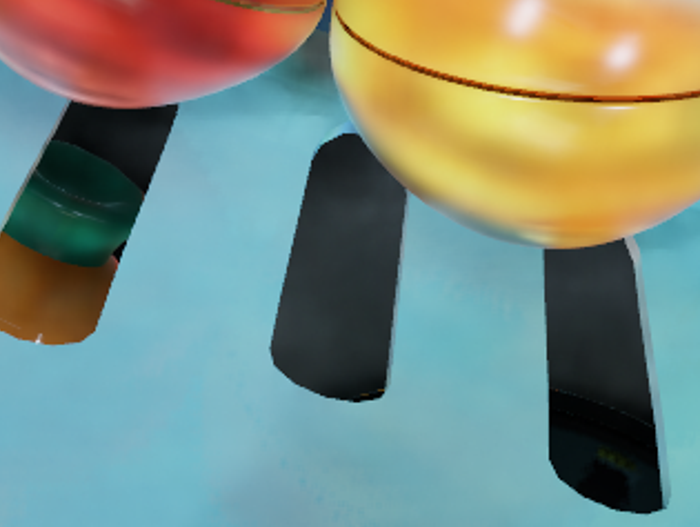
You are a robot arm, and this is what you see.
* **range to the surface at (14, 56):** 23.1cm.
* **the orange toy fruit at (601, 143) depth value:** 21.8cm.
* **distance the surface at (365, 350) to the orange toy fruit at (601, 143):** 8.1cm.
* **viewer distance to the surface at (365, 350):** 29.0cm.
